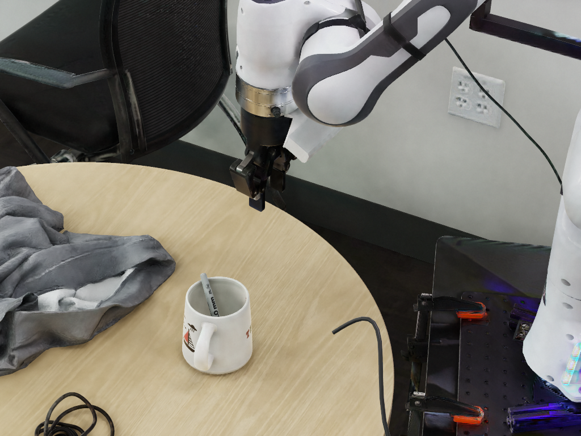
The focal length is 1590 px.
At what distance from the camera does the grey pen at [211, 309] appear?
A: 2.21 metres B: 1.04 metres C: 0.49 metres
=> A
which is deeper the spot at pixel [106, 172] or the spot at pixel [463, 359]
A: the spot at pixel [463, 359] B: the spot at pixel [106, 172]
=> B
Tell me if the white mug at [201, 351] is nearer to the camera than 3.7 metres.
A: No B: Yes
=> B
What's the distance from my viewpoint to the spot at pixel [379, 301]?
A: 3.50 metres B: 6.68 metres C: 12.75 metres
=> A
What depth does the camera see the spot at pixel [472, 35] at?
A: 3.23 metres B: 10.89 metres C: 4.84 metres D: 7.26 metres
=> A
